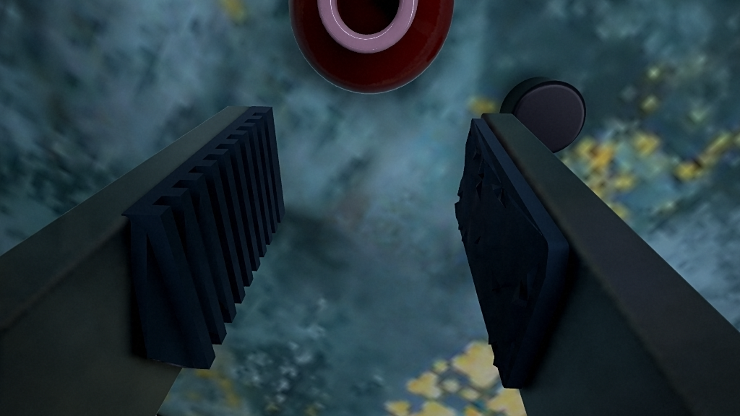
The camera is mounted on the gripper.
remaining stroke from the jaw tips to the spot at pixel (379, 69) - 35 millimeters
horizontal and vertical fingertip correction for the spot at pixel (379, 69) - right by 1 millimeter, up by 13 millimeters
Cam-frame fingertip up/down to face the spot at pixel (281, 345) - down
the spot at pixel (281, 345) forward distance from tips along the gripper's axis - 54 millimeters
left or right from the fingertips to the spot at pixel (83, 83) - left
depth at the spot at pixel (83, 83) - 139 millimeters
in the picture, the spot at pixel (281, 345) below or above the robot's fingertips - below
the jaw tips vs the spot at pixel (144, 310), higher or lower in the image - higher
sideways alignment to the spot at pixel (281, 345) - left by 47 millimeters
